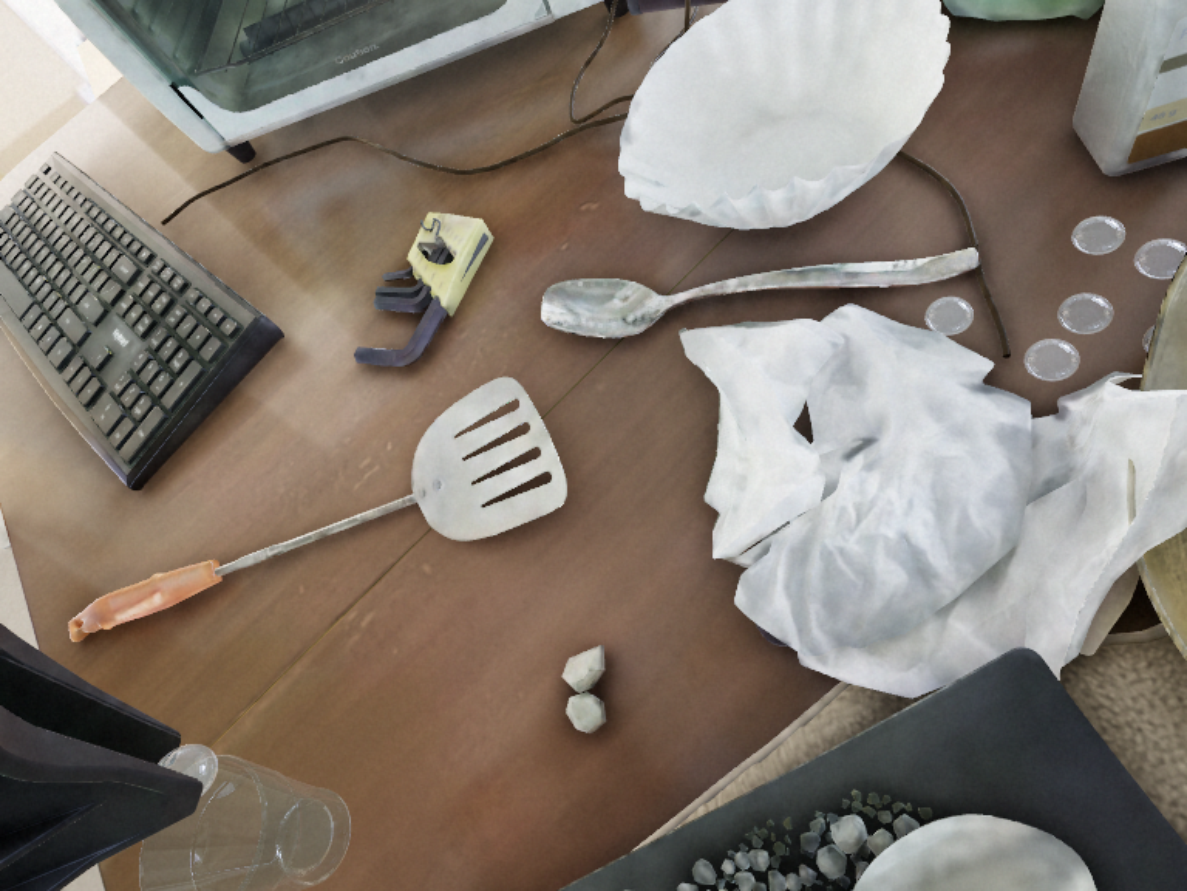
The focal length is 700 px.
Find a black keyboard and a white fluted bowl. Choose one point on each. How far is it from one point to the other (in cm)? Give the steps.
Black keyboard: pixel (116, 368), depth ~ 48.2 cm
White fluted bowl: pixel (832, 121), depth ~ 37.5 cm
Gap across the image ~ 47.5 cm
Depth gap = 48.2 - 37.5 = 10.7 cm
Straight-line distance = sqrt(gap across the image**2 + depth gap**2) = sqrt(47.5**2 + 10.7**2) = 48.7 cm
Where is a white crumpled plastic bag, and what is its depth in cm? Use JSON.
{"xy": [870, 566], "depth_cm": 23.6}
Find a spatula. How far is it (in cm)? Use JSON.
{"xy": [433, 486], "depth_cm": 35.0}
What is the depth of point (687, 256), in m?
0.38
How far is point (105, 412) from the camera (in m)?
0.46
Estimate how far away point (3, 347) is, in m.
0.58
